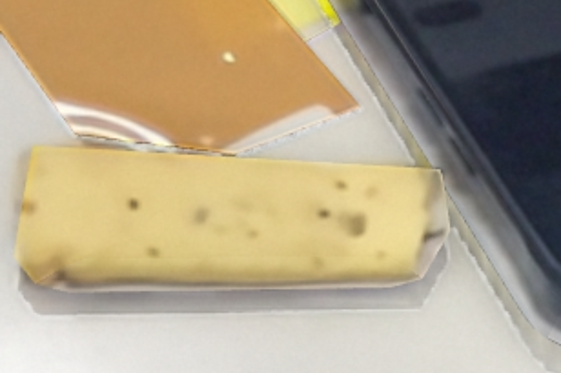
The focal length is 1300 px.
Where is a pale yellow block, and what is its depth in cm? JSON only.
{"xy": [299, 241], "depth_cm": 20.8}
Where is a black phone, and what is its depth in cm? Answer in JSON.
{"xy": [538, 0], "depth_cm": 25.3}
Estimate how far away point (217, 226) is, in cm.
20.5
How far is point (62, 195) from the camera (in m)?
0.204
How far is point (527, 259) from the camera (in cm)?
21.4
